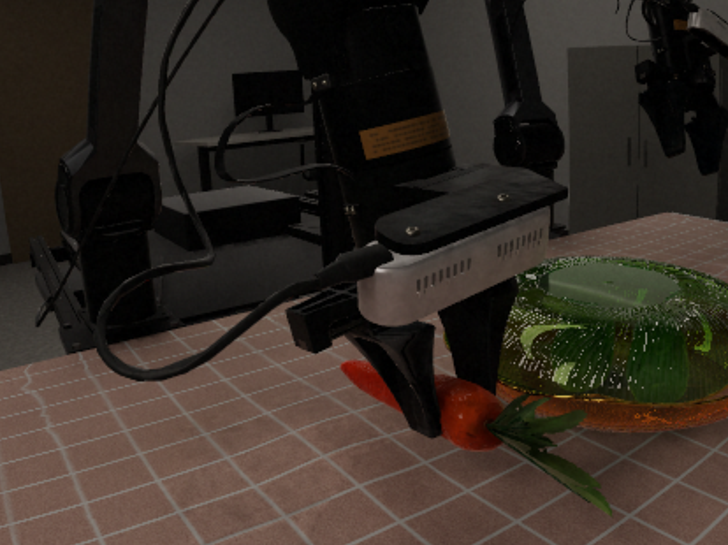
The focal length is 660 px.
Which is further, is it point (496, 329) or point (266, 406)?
point (266, 406)

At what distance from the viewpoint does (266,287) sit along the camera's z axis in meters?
0.906

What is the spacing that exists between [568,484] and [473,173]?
149mm

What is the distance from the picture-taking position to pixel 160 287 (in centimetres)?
91.1

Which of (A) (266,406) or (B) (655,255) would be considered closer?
(A) (266,406)

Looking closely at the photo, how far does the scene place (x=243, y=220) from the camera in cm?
119.6

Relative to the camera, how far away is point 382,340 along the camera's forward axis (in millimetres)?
302

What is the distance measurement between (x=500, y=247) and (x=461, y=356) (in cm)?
13.1

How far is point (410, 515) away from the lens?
1.092 ft

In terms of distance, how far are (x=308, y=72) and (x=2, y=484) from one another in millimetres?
314

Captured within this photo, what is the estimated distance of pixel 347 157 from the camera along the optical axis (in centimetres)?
29.9

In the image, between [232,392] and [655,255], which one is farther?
[655,255]

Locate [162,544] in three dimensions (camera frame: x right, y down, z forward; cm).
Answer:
(-10.4, 14.1, 31.2)

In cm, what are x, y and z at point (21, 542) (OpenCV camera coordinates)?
(-18.8, 14.8, 30.9)

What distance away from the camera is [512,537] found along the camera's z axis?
12.20 inches

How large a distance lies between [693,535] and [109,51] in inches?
21.64

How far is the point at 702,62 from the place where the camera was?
2.003 feet

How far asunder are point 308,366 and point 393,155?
28.4 cm

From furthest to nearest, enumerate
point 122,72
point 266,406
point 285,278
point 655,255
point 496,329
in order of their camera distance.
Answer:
point 285,278 > point 655,255 > point 122,72 > point 266,406 > point 496,329

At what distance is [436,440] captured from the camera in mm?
410

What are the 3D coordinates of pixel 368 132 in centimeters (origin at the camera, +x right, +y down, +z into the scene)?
(0.2, -6.2, 28.8)

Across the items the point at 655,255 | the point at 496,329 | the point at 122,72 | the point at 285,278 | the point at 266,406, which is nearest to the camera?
the point at 496,329

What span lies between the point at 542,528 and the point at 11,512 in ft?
0.991
